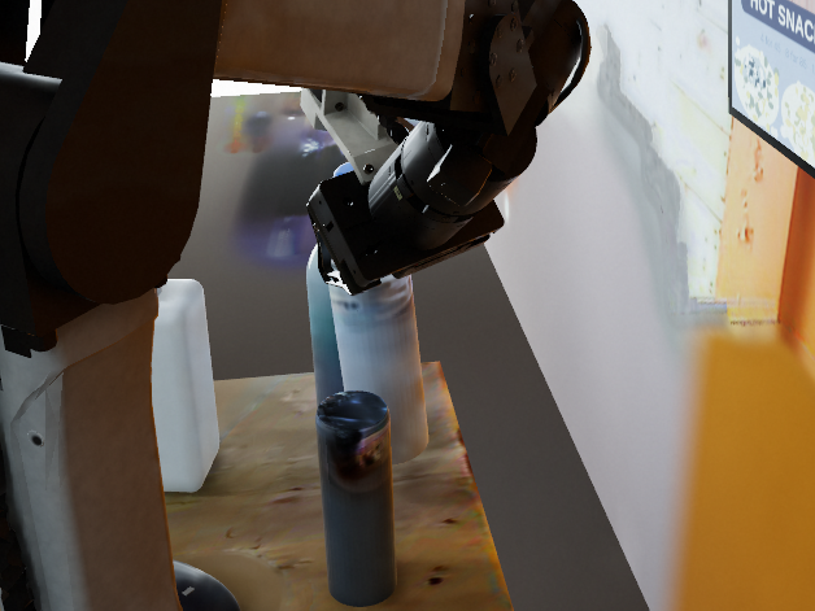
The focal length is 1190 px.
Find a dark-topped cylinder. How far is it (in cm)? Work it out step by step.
Location: (352, 485)
Opposite edges: (323, 520), (394, 515)
Span in the image = sqrt((394 - 323)^2 + (520 - 515)^2) = 71 px
Actual span: about 4.4 cm
Depth = focal length * actual span / span in the image = 1190 * 4.4 / 71 = 73.7 cm
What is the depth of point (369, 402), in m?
0.72
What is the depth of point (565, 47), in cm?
63.3
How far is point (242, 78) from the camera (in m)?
0.43
